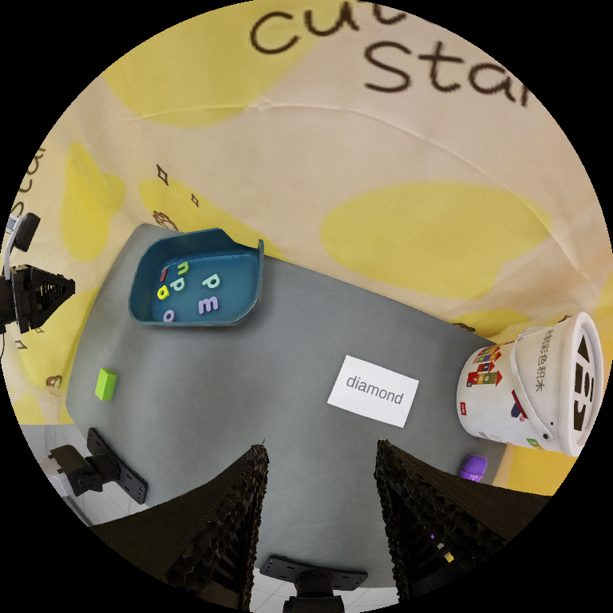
> whether the blue plastic tray at column 236, row 287 is farther from the viewer than the white word card at column 373, row 400
yes
> What's the range from the camera to the green block at column 105, row 384 (inches)? Answer in a sentence.
From the lens, the green block at column 105, row 384 is about 10.6 inches away.
> What's the depth of the surface at column 447, row 429 in this frame (inches)? Answer in a sentence.
Relative to the camera, the surface at column 447, row 429 sits at a depth of 10.6 inches.
> I'd like the distance from the camera to the white shape sorter bucket at column 513, row 400. Answer in inches. Answer in a sentence.
The depth of the white shape sorter bucket at column 513, row 400 is 6.2 inches.
> Say whether the surface at column 266, row 437 is located less than 8 inches from the camera that shot this.
no
> If I'm looking through this camera, how far away is the surface at column 143, row 414 (inches)? Answer in a sentence.
Judging by eye, the surface at column 143, row 414 is 11.1 inches from the camera.
